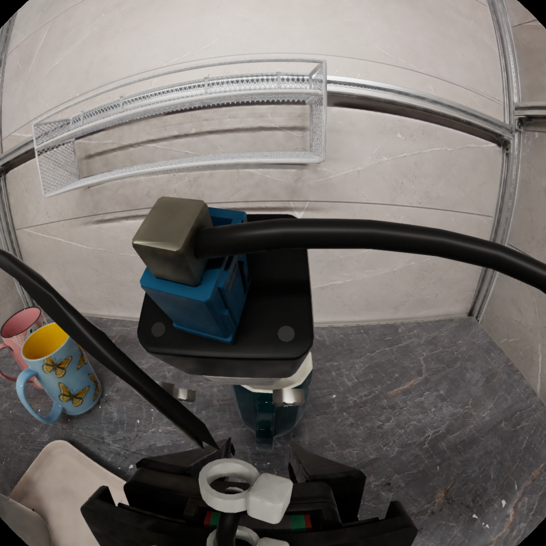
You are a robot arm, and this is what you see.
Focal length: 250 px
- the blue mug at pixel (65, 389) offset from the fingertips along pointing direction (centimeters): 9.5
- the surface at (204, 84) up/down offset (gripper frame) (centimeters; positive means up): +40.7
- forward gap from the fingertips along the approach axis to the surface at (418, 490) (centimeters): 4.9
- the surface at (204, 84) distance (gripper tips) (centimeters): 43.5
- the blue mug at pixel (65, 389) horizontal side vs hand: left
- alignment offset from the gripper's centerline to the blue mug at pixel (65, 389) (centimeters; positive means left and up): (+25.9, -3.1)
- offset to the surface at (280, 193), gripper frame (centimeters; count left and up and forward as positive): (-2.2, +26.6, +24.2)
